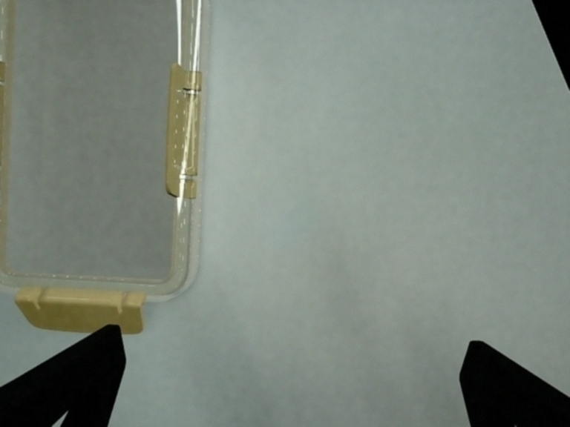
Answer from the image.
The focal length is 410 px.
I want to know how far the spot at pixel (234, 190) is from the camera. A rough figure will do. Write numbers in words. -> Twenty-two centimetres.
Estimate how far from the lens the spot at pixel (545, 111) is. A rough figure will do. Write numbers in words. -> Twenty-two centimetres.
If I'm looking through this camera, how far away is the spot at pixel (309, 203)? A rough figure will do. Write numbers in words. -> Twenty-two centimetres.
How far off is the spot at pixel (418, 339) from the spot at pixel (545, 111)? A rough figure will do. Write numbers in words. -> Fourteen centimetres.
